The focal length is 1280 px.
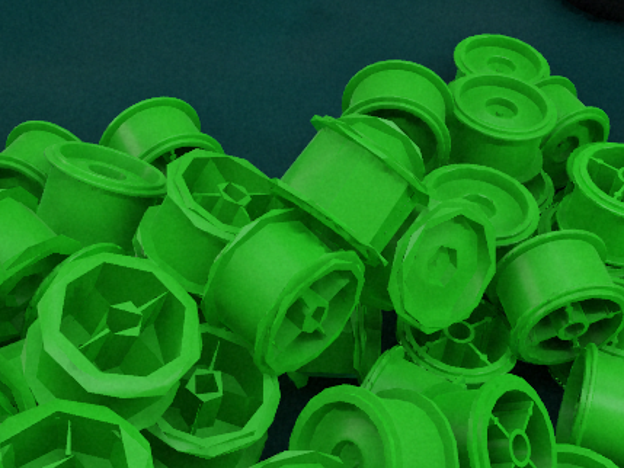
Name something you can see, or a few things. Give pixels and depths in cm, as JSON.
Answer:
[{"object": "green wheel hub", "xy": [559, 311], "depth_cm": 33.5}]

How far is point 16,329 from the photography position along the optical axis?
313mm

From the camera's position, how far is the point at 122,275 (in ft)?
0.897

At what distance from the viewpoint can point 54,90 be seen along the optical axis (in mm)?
436

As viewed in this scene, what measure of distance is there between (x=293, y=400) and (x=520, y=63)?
16.9 cm

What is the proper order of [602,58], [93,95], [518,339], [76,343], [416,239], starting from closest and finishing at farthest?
1. [76,343]
2. [416,239]
3. [518,339]
4. [93,95]
5. [602,58]

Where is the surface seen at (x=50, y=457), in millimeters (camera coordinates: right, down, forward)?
(-53, 45, 261)

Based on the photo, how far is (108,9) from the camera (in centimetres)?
47.7

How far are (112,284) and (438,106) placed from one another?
13.8 centimetres

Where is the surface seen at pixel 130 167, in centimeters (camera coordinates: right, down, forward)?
(-5.0, -1.8, 35.1)

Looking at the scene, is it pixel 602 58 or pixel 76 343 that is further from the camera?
pixel 602 58

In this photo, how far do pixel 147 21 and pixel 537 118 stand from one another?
0.160m

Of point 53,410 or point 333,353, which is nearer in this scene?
point 53,410

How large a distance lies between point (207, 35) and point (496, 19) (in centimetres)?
11.9

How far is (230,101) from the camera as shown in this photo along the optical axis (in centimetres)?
44.6

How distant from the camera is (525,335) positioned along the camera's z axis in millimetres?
331

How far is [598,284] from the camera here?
0.325 meters

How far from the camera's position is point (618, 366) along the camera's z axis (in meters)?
0.332
